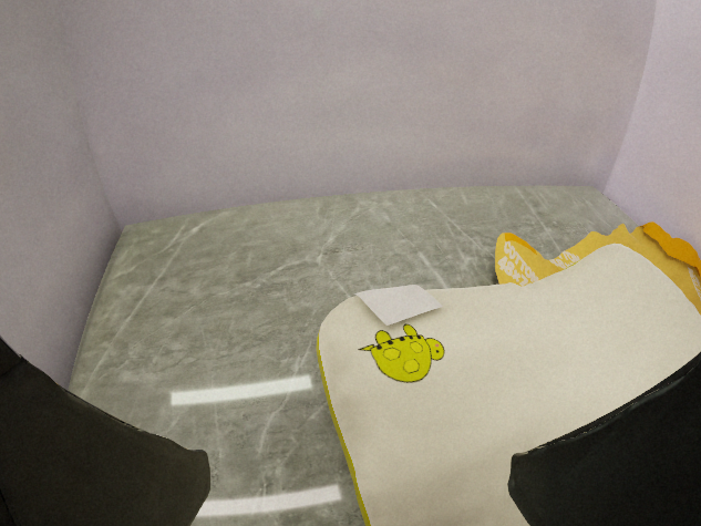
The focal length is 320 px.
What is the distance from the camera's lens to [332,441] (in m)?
0.248

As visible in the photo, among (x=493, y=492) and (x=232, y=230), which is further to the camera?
(x=232, y=230)

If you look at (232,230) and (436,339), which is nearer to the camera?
(436,339)

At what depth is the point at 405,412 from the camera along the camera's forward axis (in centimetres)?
18.1

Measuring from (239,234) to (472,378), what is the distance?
15.10 inches

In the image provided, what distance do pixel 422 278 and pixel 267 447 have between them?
0.892 feet

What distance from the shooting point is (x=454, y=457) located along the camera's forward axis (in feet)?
0.505

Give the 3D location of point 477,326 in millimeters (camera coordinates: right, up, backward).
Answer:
(98, -49, -230)

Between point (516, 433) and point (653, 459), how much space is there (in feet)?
0.521

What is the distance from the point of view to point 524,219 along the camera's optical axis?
52.8 centimetres

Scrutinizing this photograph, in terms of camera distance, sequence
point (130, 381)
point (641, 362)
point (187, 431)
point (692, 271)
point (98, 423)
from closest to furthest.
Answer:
point (98, 423) < point (641, 362) < point (187, 431) < point (130, 381) < point (692, 271)

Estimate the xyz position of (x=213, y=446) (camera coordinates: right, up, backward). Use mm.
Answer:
(-122, -163, -233)

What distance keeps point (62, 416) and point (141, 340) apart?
350mm

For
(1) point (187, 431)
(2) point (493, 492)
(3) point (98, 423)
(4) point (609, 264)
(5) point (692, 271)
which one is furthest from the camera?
(5) point (692, 271)

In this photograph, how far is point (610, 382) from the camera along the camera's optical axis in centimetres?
17.4

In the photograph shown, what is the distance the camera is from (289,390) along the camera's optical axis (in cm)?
28.3

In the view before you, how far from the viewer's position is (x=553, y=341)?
210mm

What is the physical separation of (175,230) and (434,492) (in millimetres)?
494

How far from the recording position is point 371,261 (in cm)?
42.4

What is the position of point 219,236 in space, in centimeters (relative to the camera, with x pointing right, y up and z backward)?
(-19.7, 4.0, -45.5)

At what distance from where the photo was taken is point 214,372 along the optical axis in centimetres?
29.0

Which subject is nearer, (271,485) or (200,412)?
(271,485)

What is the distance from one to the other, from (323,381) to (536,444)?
151mm
